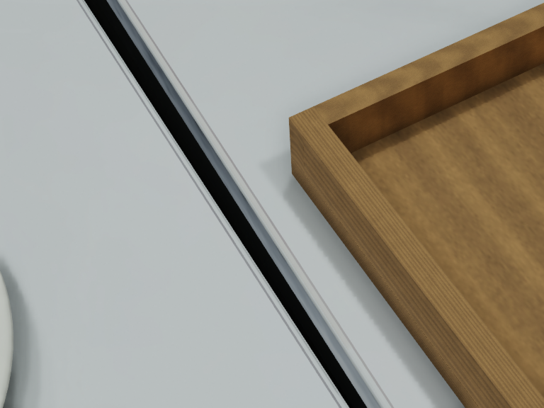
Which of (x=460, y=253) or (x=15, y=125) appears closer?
(x=460, y=253)

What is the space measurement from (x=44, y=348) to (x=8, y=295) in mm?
21

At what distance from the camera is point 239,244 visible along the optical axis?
35.2 centimetres

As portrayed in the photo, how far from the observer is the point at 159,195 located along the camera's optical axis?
0.365 meters

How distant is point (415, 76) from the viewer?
1.163 ft

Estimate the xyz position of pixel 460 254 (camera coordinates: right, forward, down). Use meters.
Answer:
(0.051, 0.337, 0.014)

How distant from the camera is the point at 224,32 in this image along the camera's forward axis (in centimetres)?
40.4

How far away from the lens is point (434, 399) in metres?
0.319

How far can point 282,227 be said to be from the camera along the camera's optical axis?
13.99 inches

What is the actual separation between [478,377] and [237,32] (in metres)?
0.155

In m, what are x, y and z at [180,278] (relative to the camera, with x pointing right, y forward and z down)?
(-0.026, 0.346, 0.021)

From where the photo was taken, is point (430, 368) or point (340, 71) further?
point (340, 71)

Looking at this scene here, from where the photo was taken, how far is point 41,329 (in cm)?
33.8

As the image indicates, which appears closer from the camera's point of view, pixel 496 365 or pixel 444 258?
pixel 496 365

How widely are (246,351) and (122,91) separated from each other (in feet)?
0.342

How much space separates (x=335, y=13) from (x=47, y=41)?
0.310 ft

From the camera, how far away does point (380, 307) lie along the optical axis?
33.7cm
